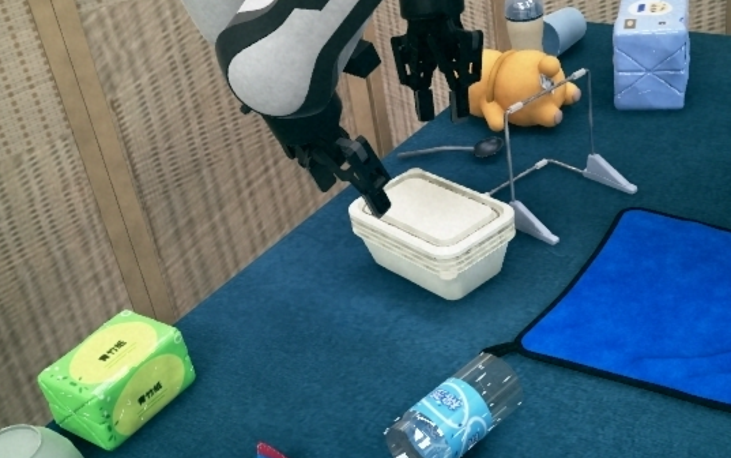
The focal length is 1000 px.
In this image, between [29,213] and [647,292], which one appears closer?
[647,292]

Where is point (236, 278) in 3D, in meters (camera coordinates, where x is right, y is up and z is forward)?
(-0.157, -0.060, 1.215)

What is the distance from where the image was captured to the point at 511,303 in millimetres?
1086

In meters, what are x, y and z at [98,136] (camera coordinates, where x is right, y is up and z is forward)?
(-0.394, 0.136, 1.475)

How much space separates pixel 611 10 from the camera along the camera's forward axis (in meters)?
1.819

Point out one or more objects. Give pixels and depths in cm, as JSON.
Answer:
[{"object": "blue towel", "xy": [647, 292], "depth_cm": 105.4}, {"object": "beige bottle", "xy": [520, 36], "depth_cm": 151.5}, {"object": "light blue wipes pack", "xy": [652, 47], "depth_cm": 136.1}, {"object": "wire stand", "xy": [524, 217], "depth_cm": 118.8}, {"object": "clear jar", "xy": [458, 404], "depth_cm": 87.9}, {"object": "green tissue pack", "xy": [87, 405], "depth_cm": 95.4}]

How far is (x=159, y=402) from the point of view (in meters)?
1.018

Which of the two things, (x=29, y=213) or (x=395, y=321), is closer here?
(x=395, y=321)

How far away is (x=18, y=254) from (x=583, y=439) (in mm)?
918

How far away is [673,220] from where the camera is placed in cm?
116.2

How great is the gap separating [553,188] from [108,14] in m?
0.667

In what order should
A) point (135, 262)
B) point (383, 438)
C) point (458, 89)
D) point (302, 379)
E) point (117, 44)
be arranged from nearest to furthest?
1. point (383, 438)
2. point (302, 379)
3. point (458, 89)
4. point (117, 44)
5. point (135, 262)

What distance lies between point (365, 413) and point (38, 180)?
715 mm

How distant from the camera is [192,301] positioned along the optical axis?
1665mm

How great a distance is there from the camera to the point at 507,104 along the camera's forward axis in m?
1.397

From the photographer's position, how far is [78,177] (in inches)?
58.46

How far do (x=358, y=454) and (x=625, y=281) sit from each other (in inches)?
14.13

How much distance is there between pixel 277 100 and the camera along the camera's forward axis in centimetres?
77.3
